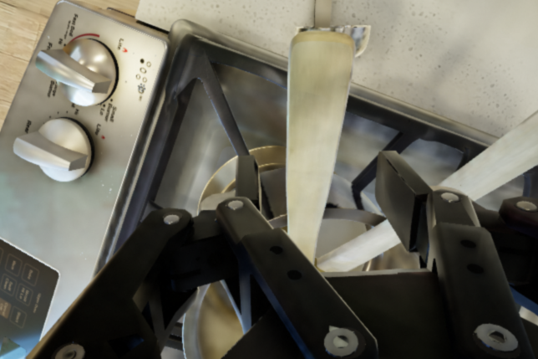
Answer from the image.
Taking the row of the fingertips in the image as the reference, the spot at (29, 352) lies below it.
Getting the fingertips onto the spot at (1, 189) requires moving 0.25 meters left, 0.11 meters down and 0.19 meters forward.
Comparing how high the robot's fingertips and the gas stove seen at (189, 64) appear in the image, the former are lower.
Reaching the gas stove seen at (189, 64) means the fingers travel 0.07 meters left, 0.02 meters up and 0.16 meters forward.
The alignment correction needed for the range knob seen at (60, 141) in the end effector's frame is 0.17 meters left and 0.05 meters down.
